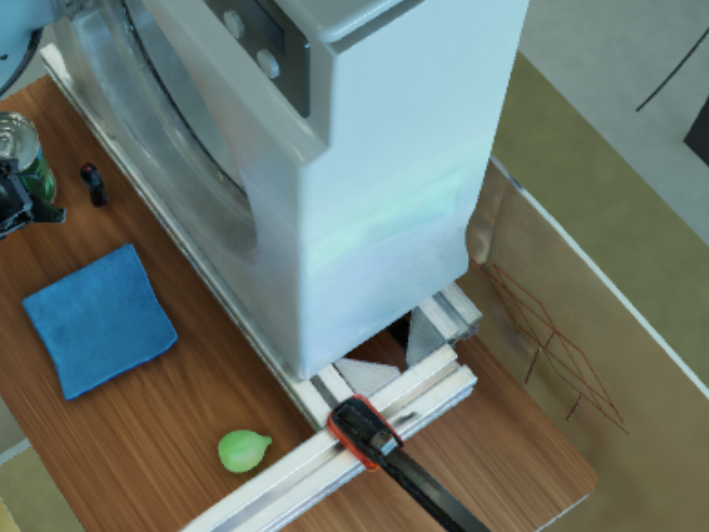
Query: Any idea how far the surface at [480, 77] is from the surface at [524, 370]?
[1] 94.8 cm [2] 45.3 cm [3] 31.3 cm [4] 65.6 cm
Result: 2
Query: Along the optical axis, what's the offset from the surface at [480, 77] to the surface at [77, 139]?
[1] 8.8 cm [2] 40.0 cm [3] 18.8 cm
Result: 2
Query: Can you tell how far the surface at [223, 337] is from the camera?
[1] 68.0 cm [2] 101.2 cm [3] 150.6 cm
Result: 2
Query: what depth is the blue cloth @ [71, 316] at
[1] 48.8 cm [2] 100.9 cm
Result: 2
Query: Which sits in front relative to the camera, the surface at [524, 370] or the surface at [365, 283]?
[1] the surface at [524, 370] [2] the surface at [365, 283]
Result: 2
Query: Estimate how far from the lens the surface at [288, 425] is.
[1] 214.8 cm [2] 1032.0 cm [3] 98.0 cm [4] 470.8 cm
Result: 3
Query: Report the depth value at the surface at [511, 294].
[1] 102.0 cm [2] 163.8 cm [3] 63.6 cm [4] 262.9 cm
Result: 1
